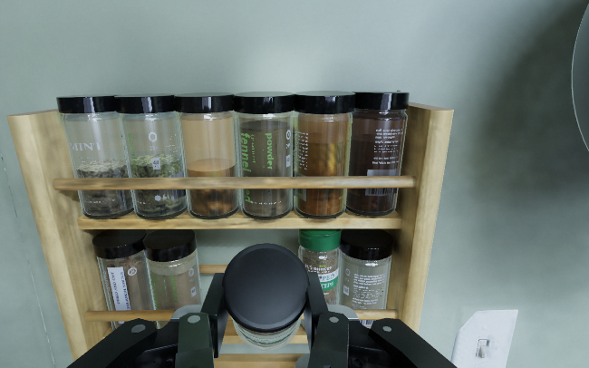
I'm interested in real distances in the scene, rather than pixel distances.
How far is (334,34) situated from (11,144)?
1.138 ft

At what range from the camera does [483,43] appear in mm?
324

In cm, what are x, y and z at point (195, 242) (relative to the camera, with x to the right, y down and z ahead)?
(-9.6, 5.7, 31.5)

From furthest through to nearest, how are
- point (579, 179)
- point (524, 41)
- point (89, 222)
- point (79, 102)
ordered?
point (579, 179) > point (524, 41) > point (89, 222) > point (79, 102)

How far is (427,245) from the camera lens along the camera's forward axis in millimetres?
275

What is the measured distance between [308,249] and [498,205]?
21.8 centimetres

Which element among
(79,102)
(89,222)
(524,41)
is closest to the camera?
(79,102)

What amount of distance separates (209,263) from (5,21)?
0.308 metres

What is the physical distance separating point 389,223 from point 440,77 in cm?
15.0

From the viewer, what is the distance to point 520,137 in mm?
351

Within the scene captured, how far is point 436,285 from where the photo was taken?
0.398 meters

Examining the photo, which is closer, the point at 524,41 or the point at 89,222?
the point at 89,222

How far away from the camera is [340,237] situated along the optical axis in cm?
31.7

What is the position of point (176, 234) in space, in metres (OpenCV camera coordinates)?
(-0.116, 0.050, 0.318)

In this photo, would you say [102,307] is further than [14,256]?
No

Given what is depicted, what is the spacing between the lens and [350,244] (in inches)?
12.14

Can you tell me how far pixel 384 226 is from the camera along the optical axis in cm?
30.3

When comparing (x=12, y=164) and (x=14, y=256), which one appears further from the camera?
(x=14, y=256)

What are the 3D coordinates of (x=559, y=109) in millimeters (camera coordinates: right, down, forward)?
(257, -72, 344)

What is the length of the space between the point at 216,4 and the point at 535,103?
31.9cm

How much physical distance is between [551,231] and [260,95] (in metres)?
0.353

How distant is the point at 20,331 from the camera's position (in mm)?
398

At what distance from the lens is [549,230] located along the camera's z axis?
38.2 centimetres
